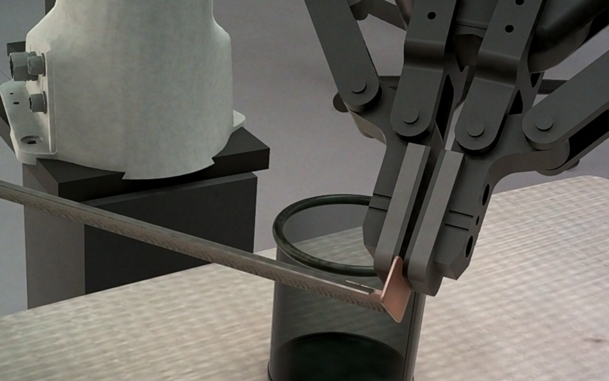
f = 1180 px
- dist the spot at pixel (52,102) to the spot at pixel (345,200) (inches): 11.5
- viewer distance to the spot at pixel (345,200) (inches): 25.7
- the spot at pixel (65,44) distance to camera (inches): 33.0
- the spot at pixel (174,169) distance from viewpoint (inches): 33.9
- measured distance the spot at pixel (104,63) to the spot at pixel (174,169) (inches): 3.6
- camera-to-spot at pixel (52,102) distance (inches): 33.5
- distance from camera to the spot at pixel (462,114) (inches): 13.0
- the spot at pixel (104,63) camera range (inches): 32.8
